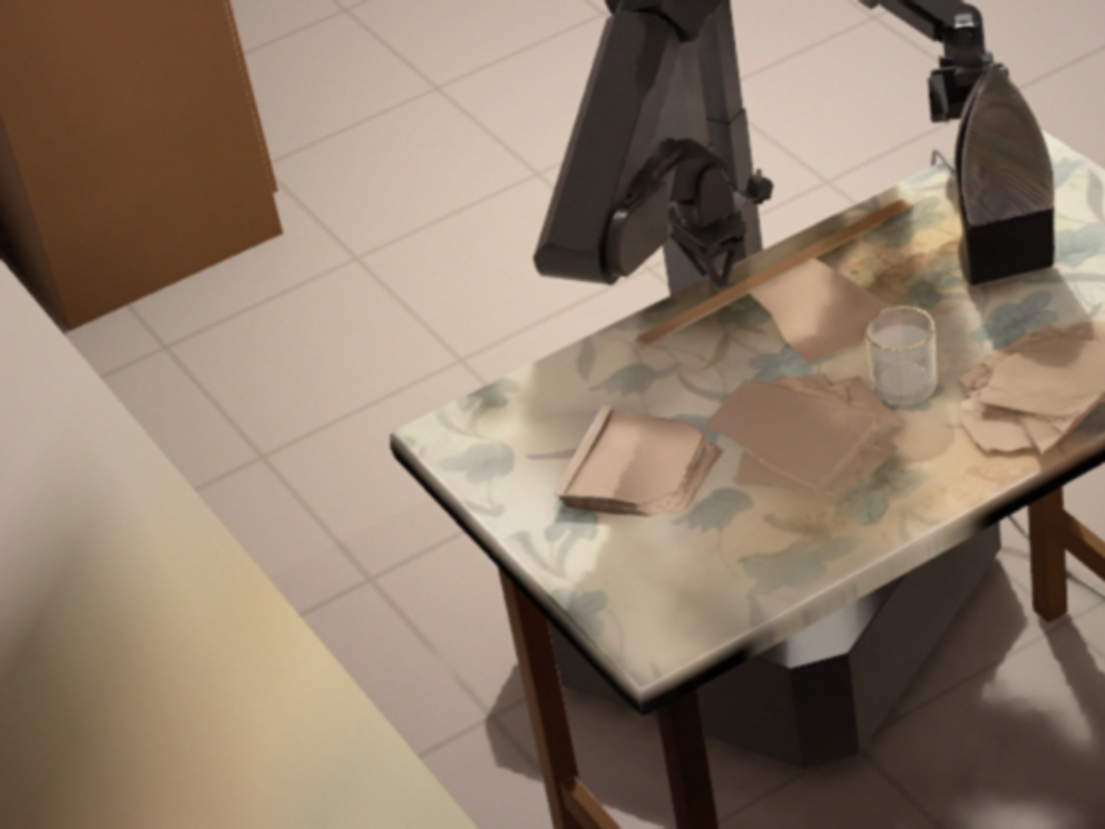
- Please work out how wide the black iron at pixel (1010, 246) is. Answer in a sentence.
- From the image, the width of the black iron at pixel (1010, 246) is estimated at 0.13 m.
